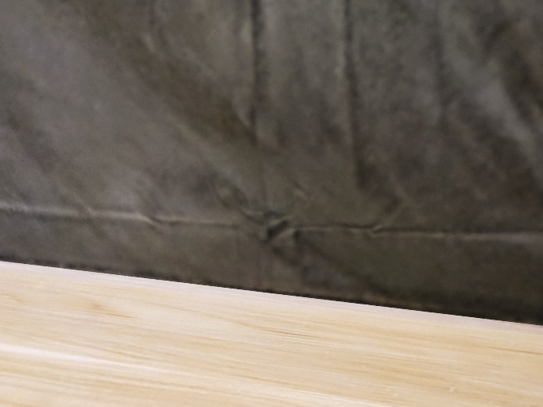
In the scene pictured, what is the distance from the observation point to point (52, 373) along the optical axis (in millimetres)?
521

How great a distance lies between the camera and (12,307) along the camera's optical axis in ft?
2.081

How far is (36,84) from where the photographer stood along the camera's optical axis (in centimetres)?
67.6

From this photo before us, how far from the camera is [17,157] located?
0.703 metres

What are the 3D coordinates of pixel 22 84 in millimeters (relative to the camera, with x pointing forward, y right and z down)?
(679, -286, -137)

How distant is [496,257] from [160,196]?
0.372 m

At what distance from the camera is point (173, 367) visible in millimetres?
530

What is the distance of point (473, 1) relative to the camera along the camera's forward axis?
1.841ft

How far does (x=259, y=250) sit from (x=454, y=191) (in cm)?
22.2

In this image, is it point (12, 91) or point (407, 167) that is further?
point (12, 91)

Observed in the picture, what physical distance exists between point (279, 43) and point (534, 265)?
0.348 metres

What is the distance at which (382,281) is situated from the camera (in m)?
0.652

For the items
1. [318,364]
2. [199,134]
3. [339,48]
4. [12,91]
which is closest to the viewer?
[318,364]

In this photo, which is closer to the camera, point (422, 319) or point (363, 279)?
point (422, 319)

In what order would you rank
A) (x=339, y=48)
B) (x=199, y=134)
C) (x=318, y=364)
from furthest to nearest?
(x=199, y=134) → (x=339, y=48) → (x=318, y=364)

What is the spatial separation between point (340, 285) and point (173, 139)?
0.248 meters

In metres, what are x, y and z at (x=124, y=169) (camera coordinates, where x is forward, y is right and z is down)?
(0.680, -0.169, -0.039)

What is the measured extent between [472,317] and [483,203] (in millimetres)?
121

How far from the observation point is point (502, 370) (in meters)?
0.528

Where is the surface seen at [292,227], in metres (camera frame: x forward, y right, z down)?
(0.656, 0.023, 0.027)

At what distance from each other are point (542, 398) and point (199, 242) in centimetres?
38.1

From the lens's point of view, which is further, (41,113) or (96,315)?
(41,113)

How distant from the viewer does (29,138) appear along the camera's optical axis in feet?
2.274
